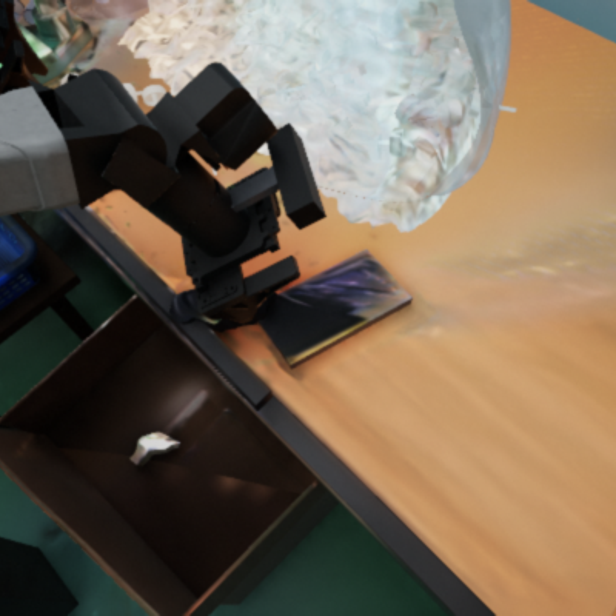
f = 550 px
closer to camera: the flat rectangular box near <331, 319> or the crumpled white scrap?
the flat rectangular box

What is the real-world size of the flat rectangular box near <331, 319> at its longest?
about 15.9 centimetres

